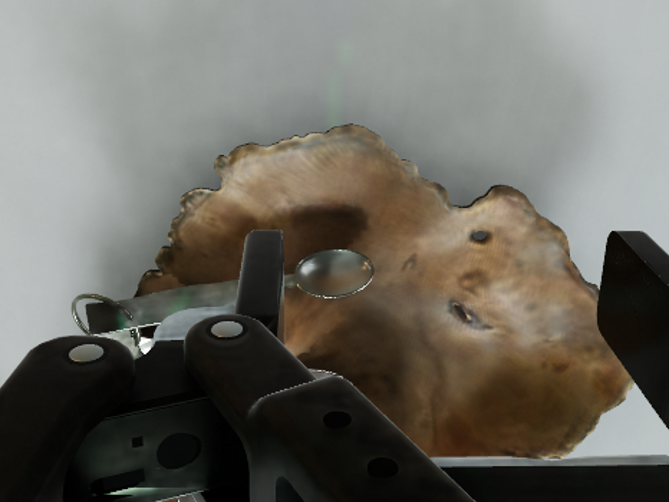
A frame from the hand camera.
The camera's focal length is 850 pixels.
Question: Which of pixel (389, 273) and pixel (340, 392) is at the greater distance from the camera?
[1] pixel (340, 392)
[2] pixel (389, 273)
Answer: 2

Question: Please determine whether pixel (590, 382) is closer to the camera than pixel (226, 362).
[1] Yes
[2] No
Answer: 2

Question: I need to know: is pixel (365, 321) nearer the camera than pixel (340, 445) is?
[1] Yes
[2] No
Answer: 2

Question: How far away does pixel (82, 151) sit from the point where this was shot?
[1] 20.1 centimeters
[2] 38.1 centimeters
Answer: 2

